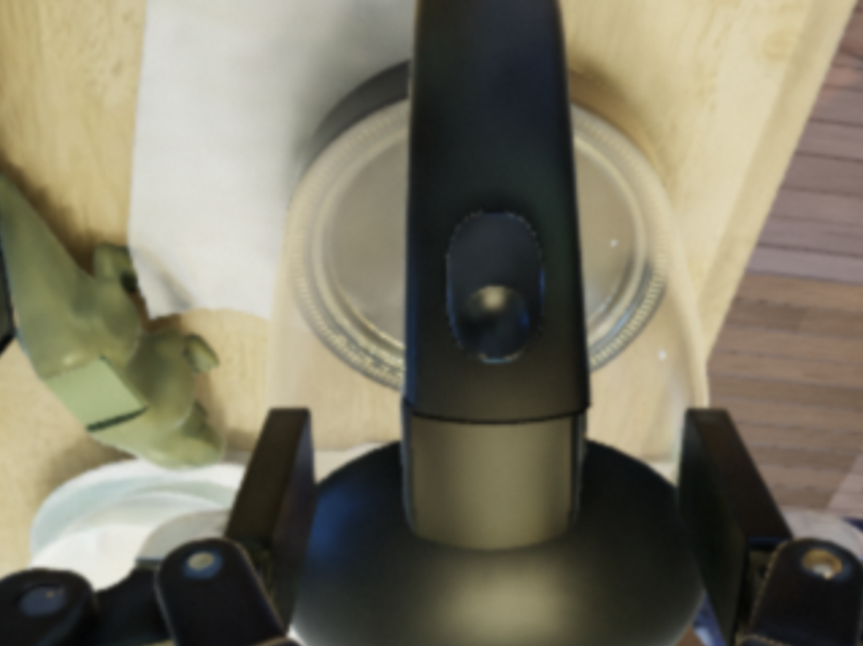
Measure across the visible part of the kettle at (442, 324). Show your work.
Physical span ≈ 12.8 cm
Edges: (271, 324), (700, 324)
Apparent span = 700 − 271 = 429 px
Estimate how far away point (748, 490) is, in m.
0.138
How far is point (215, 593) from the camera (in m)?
0.114
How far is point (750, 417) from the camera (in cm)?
176.1
